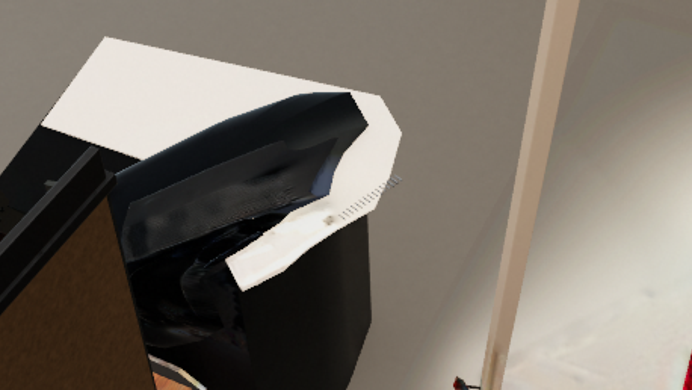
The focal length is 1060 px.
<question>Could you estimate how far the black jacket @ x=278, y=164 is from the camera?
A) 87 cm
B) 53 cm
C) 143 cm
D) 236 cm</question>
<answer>C</answer>
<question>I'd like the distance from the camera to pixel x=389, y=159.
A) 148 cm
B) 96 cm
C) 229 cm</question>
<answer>A</answer>
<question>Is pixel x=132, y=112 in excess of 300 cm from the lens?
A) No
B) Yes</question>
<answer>A</answer>
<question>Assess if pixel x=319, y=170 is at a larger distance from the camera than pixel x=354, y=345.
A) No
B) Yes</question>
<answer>A</answer>
